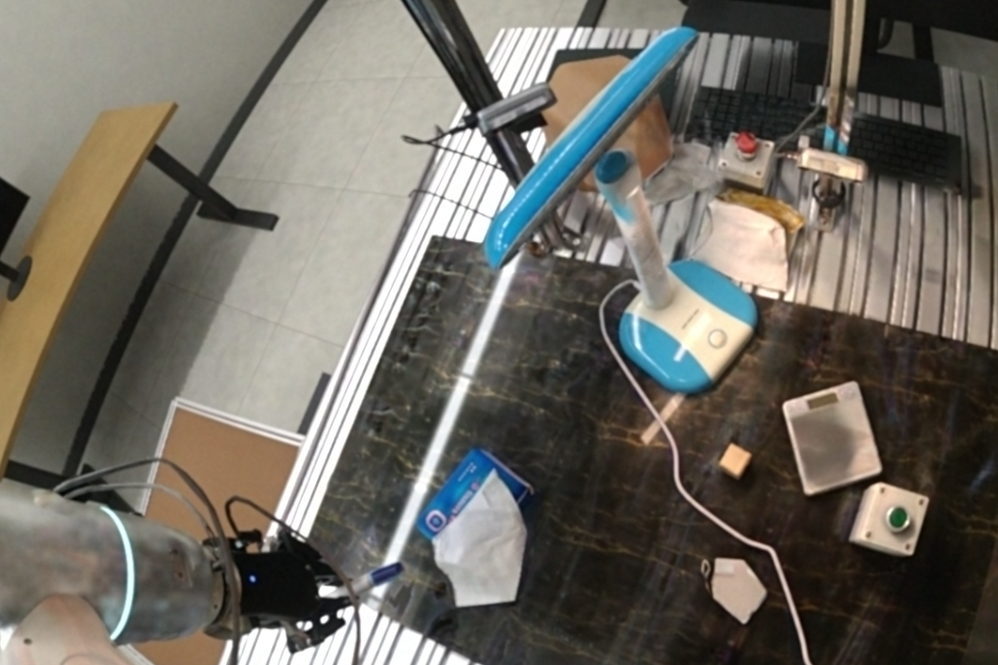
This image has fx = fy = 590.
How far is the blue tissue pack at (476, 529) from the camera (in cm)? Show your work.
Actual span ≈ 15.0 cm
Endpoints: (417, 519), (526, 538)
Span in the image = √((526 - 417)² + (538 - 519)²) = 111 px
Depth = focal length × actual span / span in the image = 590 × 15.0 / 111 = 79.7 cm
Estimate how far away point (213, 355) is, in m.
2.246
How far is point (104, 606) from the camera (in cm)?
28.3
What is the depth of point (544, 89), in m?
0.584
